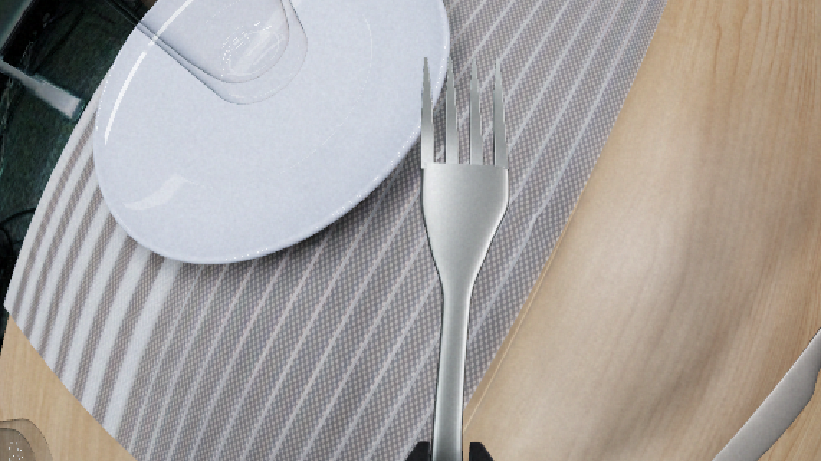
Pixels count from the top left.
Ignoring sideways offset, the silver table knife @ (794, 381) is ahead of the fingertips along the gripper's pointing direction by 2.2 cm.
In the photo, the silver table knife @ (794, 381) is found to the right of the gripper.
